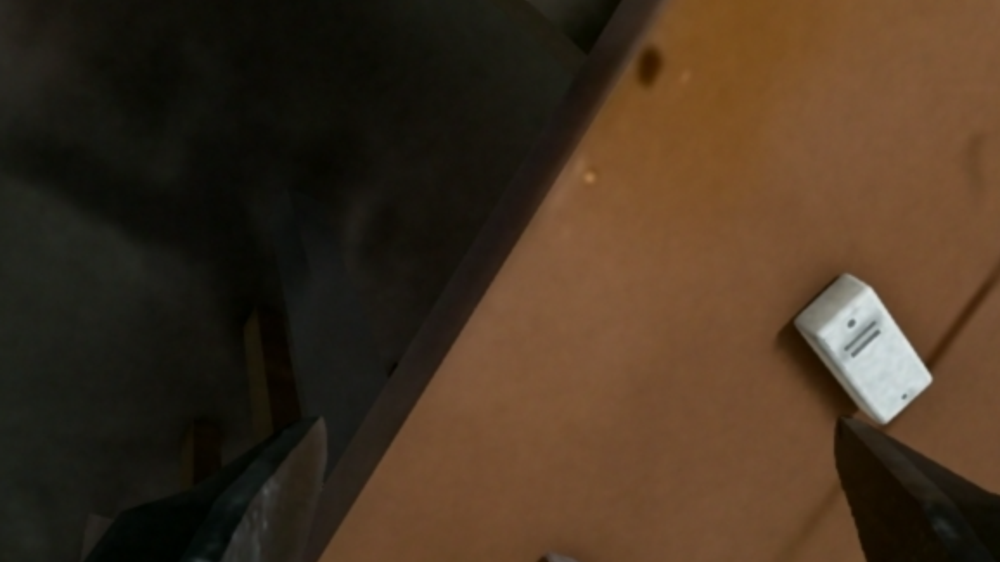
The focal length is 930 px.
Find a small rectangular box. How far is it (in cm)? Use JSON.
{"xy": [867, 325], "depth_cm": 26.9}
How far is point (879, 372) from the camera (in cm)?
27.9
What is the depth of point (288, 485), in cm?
11.3
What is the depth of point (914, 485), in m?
0.104
